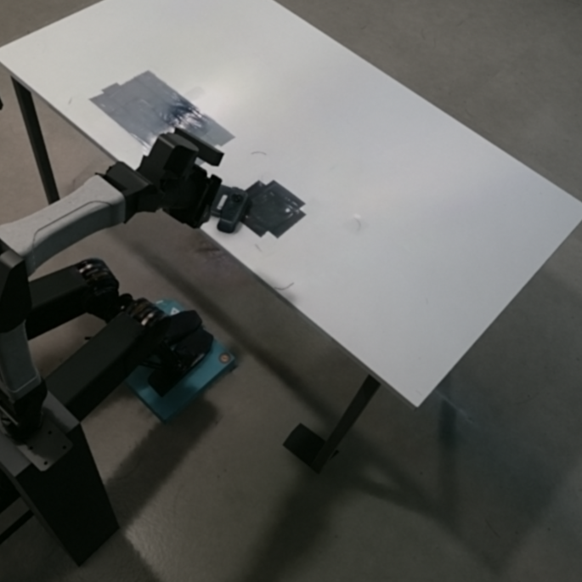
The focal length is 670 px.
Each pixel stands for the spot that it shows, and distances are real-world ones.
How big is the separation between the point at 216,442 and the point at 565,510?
3.549 ft

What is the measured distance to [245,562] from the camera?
6.005 feet

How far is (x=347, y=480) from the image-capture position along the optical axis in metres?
1.99

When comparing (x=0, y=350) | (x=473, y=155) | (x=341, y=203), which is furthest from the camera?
(x=473, y=155)

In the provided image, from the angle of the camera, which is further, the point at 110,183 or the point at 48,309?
the point at 48,309

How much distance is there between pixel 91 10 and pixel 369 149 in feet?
2.92

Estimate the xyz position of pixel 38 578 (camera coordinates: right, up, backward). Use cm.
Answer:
(-66.4, -75.6, -174.8)

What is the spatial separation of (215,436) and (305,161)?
887 millimetres

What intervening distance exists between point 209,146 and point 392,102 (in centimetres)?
86.2

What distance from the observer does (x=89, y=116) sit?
164.7 cm

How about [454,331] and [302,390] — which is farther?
[302,390]

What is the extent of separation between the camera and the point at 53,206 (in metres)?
0.93

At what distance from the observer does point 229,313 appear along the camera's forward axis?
2265 millimetres

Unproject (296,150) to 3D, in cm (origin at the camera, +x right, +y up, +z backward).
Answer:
(1.3, 35.0, -166.6)

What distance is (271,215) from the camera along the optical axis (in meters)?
1.54

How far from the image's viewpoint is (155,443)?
1.99 meters

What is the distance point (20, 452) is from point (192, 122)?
897mm

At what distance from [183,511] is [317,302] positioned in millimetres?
841

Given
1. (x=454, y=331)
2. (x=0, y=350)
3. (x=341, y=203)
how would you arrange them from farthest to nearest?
1. (x=341, y=203)
2. (x=454, y=331)
3. (x=0, y=350)

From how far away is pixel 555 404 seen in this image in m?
2.22

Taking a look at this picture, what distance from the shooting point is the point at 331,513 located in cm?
193.1

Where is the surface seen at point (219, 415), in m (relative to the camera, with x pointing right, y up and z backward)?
(-0.221, -0.384, -2.059)

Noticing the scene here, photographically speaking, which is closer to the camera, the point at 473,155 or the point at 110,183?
the point at 110,183
